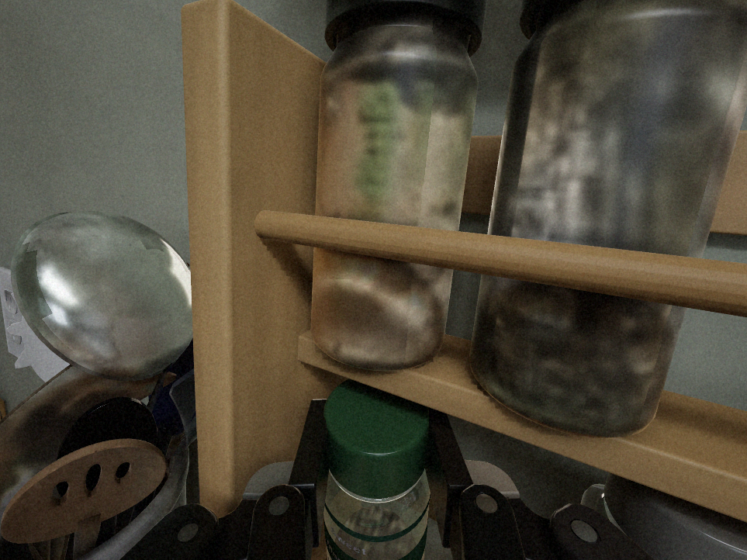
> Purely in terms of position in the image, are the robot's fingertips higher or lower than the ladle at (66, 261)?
Lower.
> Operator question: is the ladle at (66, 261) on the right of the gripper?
No.
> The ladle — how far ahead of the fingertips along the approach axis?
Around 30mm.
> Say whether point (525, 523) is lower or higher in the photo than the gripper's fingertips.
Lower.
